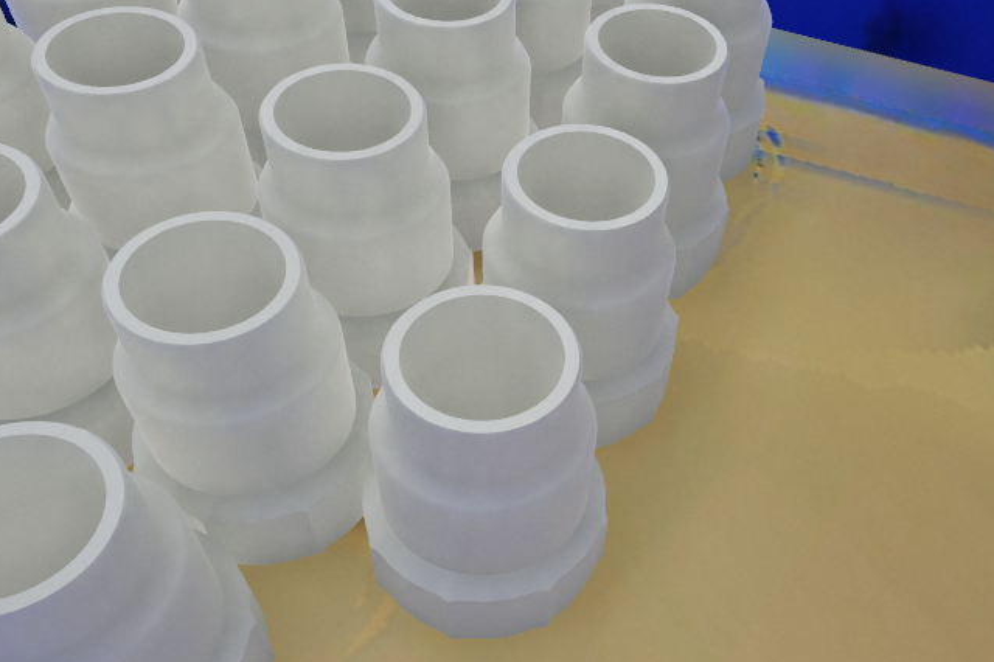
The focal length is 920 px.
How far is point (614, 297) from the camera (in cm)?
16.5
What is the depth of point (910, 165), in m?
0.260
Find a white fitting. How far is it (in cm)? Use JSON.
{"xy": [472, 395], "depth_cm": 16.1}
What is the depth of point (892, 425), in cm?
20.5
